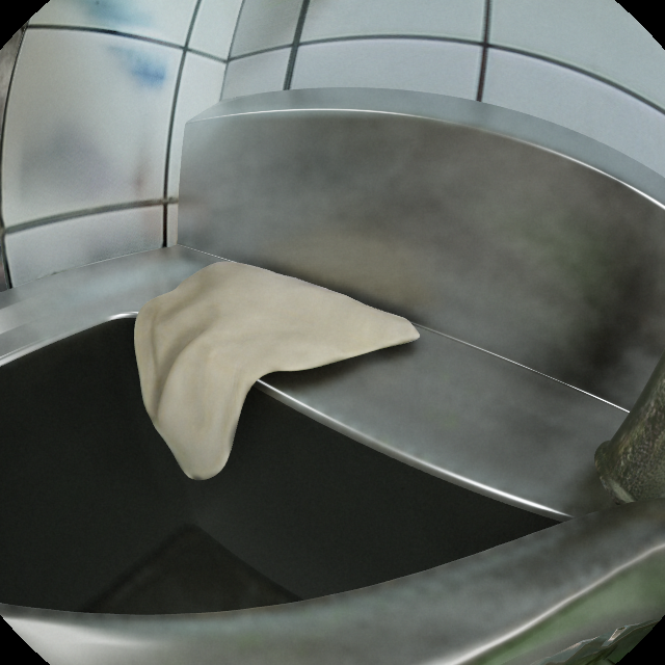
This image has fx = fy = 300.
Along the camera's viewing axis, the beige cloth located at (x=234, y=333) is 112 millimetres out.
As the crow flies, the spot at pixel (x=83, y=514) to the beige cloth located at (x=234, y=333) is 169 millimetres.
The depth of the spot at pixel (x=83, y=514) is 120 millimetres.
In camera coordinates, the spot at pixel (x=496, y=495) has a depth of 70 millimetres.
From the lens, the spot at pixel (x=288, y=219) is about 166 millimetres away.
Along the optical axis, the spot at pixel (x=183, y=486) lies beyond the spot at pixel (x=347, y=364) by 72 millimetres.
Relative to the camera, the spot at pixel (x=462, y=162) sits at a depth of 111 millimetres.
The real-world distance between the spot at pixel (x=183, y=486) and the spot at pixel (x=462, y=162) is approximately 274 millimetres.
